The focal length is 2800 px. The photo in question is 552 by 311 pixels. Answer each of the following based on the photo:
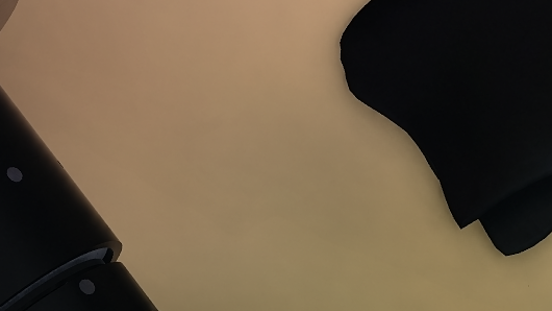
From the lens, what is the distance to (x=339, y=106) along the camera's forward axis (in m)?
1.731

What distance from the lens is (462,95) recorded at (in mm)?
1700

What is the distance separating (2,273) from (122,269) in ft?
0.222

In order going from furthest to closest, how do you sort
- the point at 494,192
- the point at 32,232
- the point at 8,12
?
1. the point at 494,192
2. the point at 8,12
3. the point at 32,232

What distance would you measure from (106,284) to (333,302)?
41.7 centimetres

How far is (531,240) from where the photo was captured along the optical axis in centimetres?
169.0

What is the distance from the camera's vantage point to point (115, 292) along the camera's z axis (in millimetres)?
1313

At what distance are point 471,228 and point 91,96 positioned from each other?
25.1 centimetres

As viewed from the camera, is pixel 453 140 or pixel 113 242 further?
pixel 453 140

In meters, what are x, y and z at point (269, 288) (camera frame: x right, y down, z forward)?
(-0.004, 0.082, 1.719)

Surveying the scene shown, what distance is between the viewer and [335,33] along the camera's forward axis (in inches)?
68.41

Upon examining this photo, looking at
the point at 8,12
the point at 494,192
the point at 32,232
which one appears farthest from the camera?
the point at 494,192

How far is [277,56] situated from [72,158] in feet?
0.467

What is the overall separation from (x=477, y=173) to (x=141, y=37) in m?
0.231

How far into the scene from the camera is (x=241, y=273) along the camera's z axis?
1.722 meters

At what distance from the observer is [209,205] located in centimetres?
173.1

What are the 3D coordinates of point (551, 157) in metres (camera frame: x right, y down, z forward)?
(0.166, 0.001, 1.682)

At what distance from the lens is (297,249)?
1.721 meters

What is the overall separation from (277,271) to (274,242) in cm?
1.8

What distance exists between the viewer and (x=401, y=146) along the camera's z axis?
1723 millimetres

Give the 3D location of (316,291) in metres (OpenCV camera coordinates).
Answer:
(0.025, 0.083, 1.716)

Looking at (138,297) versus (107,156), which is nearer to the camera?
(138,297)
